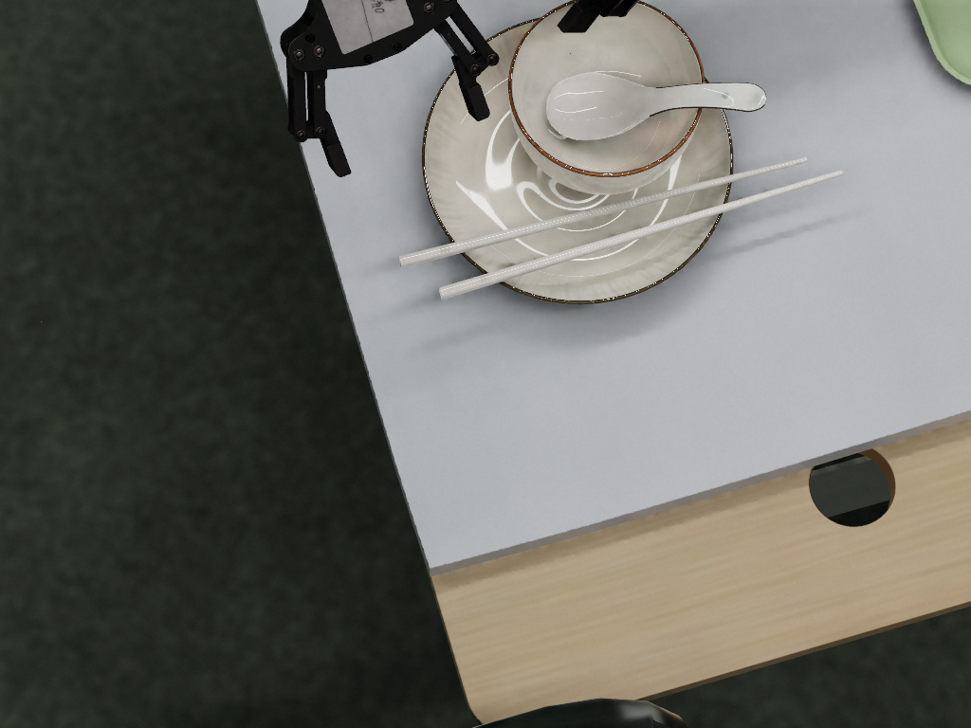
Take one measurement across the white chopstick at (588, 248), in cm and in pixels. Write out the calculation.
Actual span ≈ 24.4 cm
Endpoints: (440, 293), (842, 173)
Span in pixels = √((842 − 440)² + (293 − 173)²) = 420 px
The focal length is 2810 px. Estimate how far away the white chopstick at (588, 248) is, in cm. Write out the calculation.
Distance = focal length × actual span ÷ span in pixels = 2810 × 24.4 ÷ 420 = 163.2 cm
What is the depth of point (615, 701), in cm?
146.0
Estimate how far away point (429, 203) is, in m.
1.655
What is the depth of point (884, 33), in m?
1.690
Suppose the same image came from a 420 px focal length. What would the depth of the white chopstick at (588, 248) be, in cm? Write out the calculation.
Distance = focal length × actual span ÷ span in pixels = 420 × 24.4 ÷ 420 = 24.4 cm
